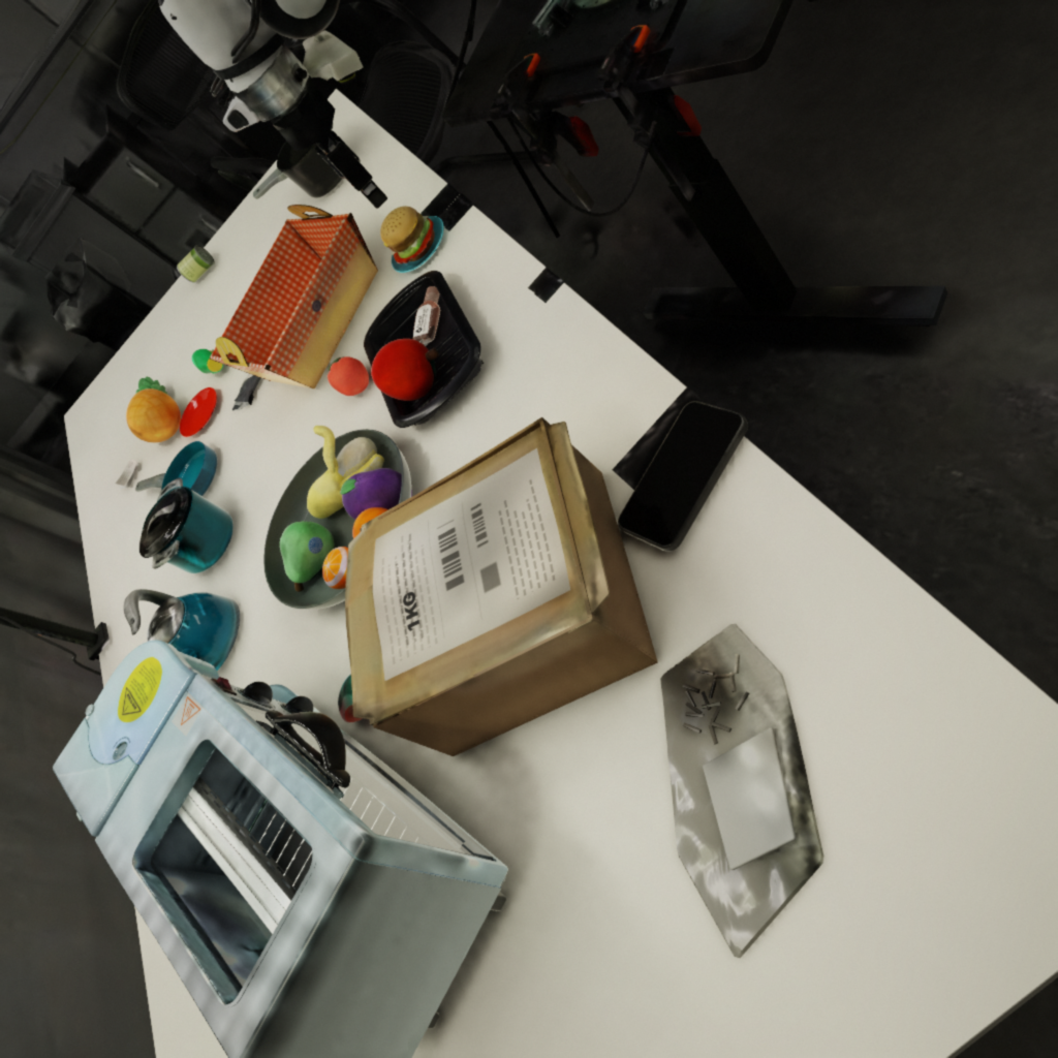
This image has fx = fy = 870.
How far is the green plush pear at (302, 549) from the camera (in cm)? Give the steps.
Physical size ≈ 7.2 cm
Opposite edges: (285, 569), (323, 526)
Size in pixels = sqrt((323 - 285)^2 + (569 - 526)^2) = 57 px
Distance from the camera = focal length * physical size / size in pixels = 870 * 7.2 / 57 = 109.9 cm
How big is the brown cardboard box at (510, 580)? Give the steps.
Physical size ≈ 28.7 cm
Opposite edges: (349, 655), (619, 531)
Size in pixels = sqrt((619 - 349)^2 + (655 - 531)^2) = 297 px
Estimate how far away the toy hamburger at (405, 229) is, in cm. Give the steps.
Physical size ≈ 7.7 cm
Opposite edges: (392, 210), (424, 255)
Size in pixels = sqrt((424 - 392)^2 + (255 - 210)^2) = 55 px
Distance from the camera = focal length * physical size / size in pixels = 870 * 7.7 / 55 = 121.8 cm
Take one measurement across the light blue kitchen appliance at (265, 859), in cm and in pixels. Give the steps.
Physical size ≈ 25.5 cm
Opposite edges: (174, 968), (362, 746)
Size in pixels = sqrt((362 - 174)^2 + (968 - 746)^2) = 291 px
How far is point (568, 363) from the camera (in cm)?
101.4
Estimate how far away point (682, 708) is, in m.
0.75
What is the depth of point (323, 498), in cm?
111.6
